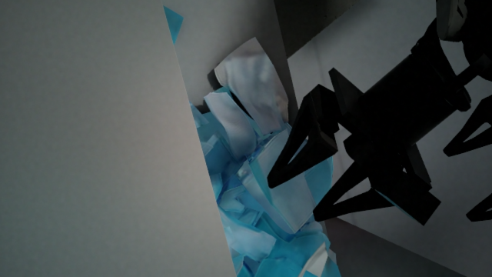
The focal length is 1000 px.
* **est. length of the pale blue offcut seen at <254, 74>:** 8.5 centimetres
